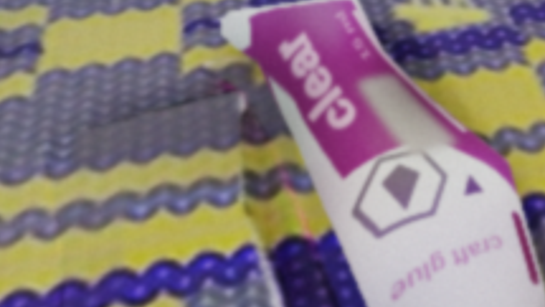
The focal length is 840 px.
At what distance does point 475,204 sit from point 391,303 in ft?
0.098

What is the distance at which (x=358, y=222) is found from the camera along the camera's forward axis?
18.5cm

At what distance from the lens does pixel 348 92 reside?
211 millimetres

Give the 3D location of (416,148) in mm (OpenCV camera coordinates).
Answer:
(34, -1, 195)

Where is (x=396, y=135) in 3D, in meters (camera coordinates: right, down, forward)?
(0.030, -0.004, 0.199)

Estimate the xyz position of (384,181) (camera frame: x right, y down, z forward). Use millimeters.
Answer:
(25, 6, 189)

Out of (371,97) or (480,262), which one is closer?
(480,262)

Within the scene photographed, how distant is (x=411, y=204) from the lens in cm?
18.3

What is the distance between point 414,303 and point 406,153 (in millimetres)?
40

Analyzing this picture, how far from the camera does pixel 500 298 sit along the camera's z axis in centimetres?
16.5

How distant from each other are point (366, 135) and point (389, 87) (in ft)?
0.058

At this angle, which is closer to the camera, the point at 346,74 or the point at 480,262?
the point at 480,262

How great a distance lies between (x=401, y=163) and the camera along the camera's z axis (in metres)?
0.192

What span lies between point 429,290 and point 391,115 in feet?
0.169

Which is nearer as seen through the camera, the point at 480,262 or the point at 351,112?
the point at 480,262

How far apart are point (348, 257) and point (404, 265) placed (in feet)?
0.047

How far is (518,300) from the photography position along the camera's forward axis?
0.541ft

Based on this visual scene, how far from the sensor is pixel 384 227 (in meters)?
0.181

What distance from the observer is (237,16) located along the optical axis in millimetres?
235

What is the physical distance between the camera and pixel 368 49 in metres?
0.221
